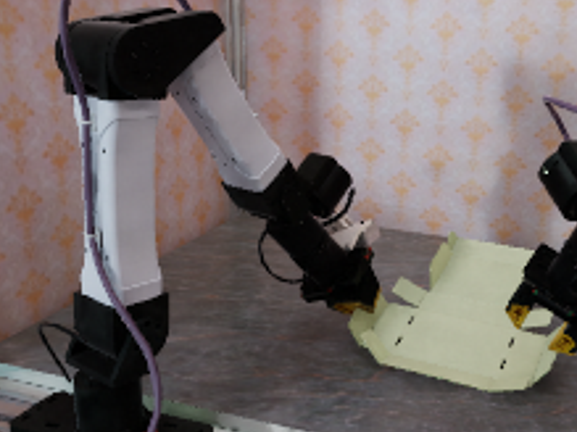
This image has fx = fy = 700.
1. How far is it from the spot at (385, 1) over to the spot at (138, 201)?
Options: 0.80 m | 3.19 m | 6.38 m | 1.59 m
0.80 m
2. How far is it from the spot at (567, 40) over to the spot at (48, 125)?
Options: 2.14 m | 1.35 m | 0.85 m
0.85 m
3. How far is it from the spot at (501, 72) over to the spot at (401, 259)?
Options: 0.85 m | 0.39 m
0.39 m
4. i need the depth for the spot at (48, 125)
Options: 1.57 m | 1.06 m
1.06 m
